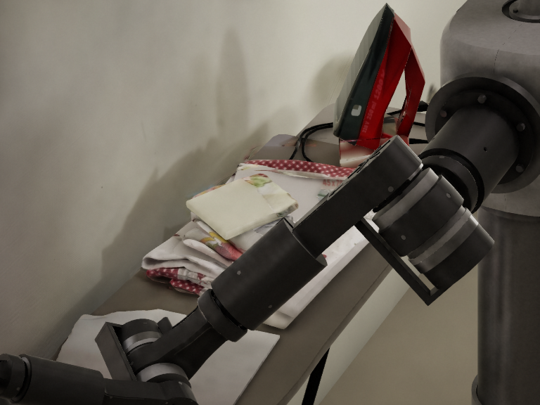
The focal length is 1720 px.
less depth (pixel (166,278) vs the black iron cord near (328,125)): pixel (166,278)
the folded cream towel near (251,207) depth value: 3.0 meters
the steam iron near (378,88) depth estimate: 3.2 meters
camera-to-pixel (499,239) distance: 2.5 meters
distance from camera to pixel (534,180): 2.3 meters
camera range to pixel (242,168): 3.2 meters
